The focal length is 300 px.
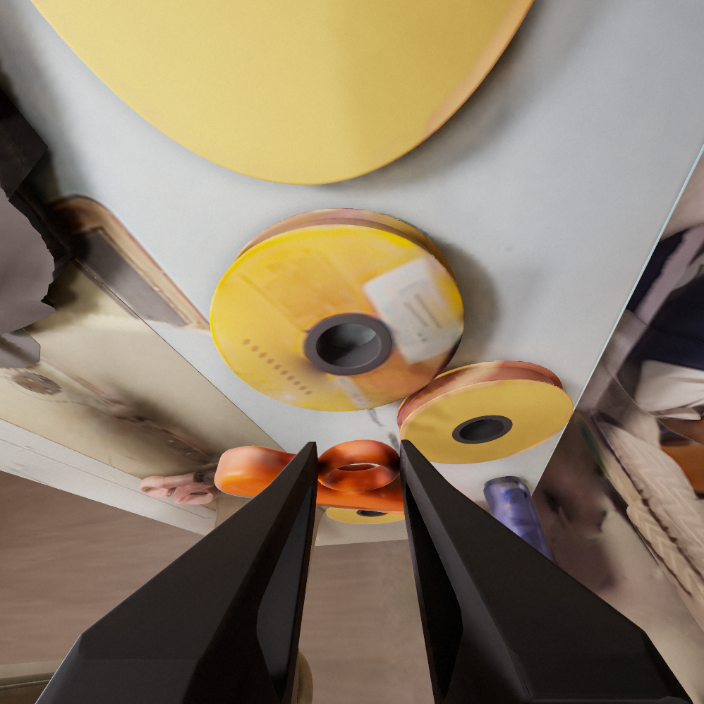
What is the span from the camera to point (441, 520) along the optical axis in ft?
0.20

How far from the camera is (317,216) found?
0.11 m

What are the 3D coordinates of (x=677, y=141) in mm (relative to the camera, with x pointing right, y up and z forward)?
(110, 71, 101)

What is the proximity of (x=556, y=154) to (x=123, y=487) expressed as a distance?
1.546 ft

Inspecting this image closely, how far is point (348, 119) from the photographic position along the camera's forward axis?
0.08m

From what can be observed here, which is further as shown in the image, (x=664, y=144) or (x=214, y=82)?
(x=664, y=144)

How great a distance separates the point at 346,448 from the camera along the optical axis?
0.346 feet

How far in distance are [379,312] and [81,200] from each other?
122mm

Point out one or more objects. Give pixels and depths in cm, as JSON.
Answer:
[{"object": "ribbon spool", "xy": [513, 400], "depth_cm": 19.0}, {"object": "orange thread snips", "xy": [358, 480], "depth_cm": 12.5}, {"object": "pink scissors", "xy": [152, 483], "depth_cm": 31.2}]

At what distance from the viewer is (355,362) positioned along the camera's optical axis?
0.16 meters

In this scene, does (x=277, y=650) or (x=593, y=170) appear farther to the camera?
(x=593, y=170)

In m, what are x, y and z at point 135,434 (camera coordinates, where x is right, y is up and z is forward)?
(-0.180, -0.068, 0.249)

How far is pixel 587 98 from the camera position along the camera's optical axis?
9.2 cm

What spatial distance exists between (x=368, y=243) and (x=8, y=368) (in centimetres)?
23.5

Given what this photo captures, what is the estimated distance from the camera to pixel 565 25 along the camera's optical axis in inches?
3.19

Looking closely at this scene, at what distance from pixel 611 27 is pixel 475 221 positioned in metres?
0.06

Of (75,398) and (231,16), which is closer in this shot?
(231,16)

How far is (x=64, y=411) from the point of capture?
0.727 ft
